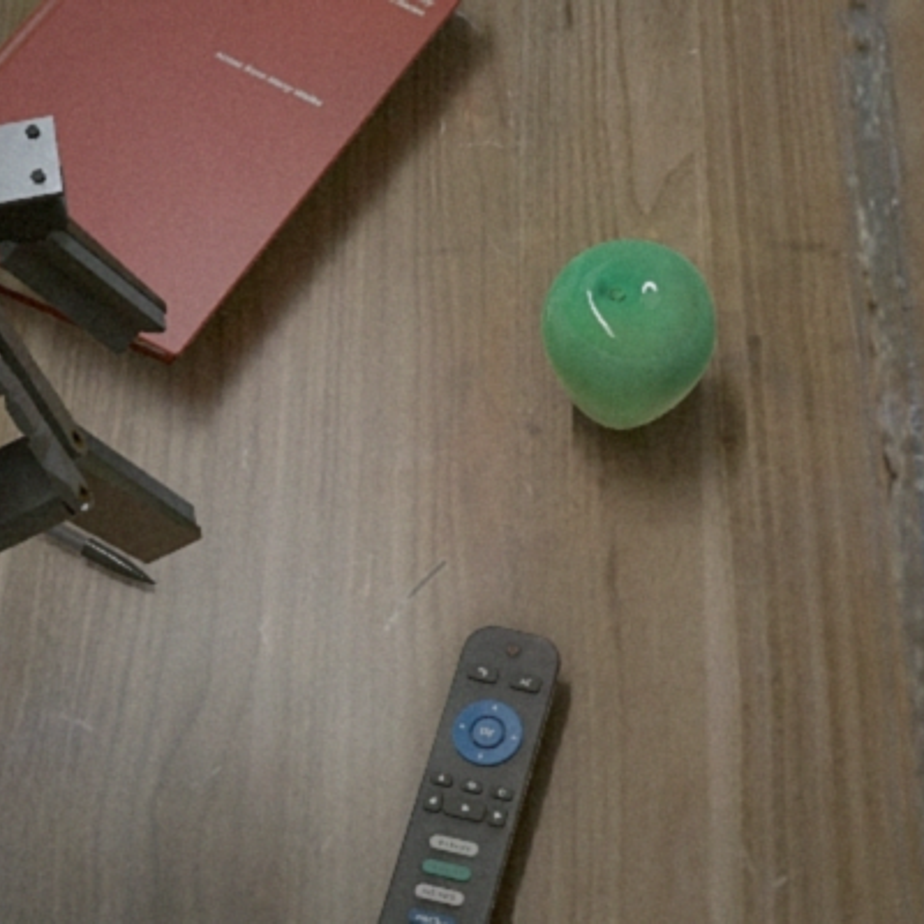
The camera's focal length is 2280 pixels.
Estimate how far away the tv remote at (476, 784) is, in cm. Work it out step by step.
Physical size ≈ 3.9 cm
Opposite edges: (425, 769), (523, 799)
Apparent size = √((523 − 425)² + (799 − 769)²) = 102 px
Depth = focal length × physical size / apparent size = 2280 × 3.9 / 102 = 87.2 cm
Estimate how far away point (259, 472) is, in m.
0.932
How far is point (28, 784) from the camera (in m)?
0.862
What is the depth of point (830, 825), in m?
0.862
